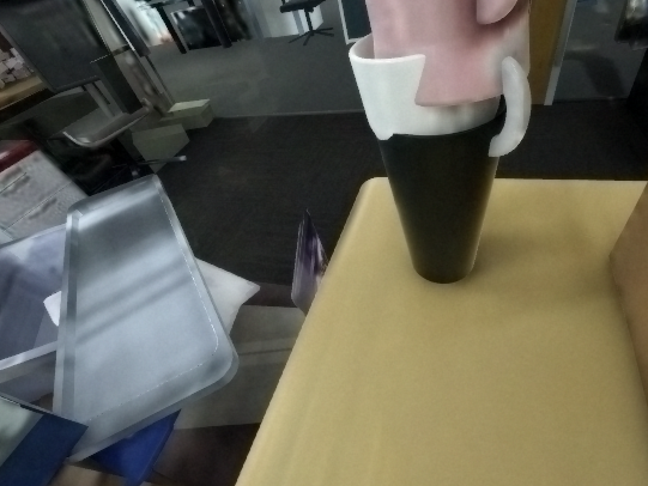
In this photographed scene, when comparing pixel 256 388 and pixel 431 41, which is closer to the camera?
pixel 431 41

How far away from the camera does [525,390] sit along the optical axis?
17.2cm

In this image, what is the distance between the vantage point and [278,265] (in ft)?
4.711

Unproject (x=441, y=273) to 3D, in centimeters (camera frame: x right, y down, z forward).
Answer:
(8.6, 2.1, 22.0)

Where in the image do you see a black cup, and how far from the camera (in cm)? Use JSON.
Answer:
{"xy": [435, 205], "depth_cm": 16.8}

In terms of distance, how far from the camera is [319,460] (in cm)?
18.2

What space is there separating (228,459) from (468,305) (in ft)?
1.809

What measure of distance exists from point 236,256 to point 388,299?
1.382 metres

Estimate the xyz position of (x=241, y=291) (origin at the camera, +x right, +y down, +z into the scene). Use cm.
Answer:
(-17.4, 10.4, 73.9)

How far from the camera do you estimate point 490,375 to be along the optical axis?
0.182 meters

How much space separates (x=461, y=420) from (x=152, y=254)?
588 mm

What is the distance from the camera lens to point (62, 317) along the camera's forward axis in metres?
0.543

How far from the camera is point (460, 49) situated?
110 mm

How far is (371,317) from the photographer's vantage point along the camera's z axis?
0.754 ft

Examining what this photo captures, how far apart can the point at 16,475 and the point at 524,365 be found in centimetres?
43.8

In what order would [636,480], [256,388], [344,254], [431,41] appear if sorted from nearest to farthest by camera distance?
[431,41] < [636,480] < [344,254] < [256,388]

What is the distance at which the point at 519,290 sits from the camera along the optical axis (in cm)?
21.0

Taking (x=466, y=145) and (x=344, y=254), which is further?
(x=344, y=254)
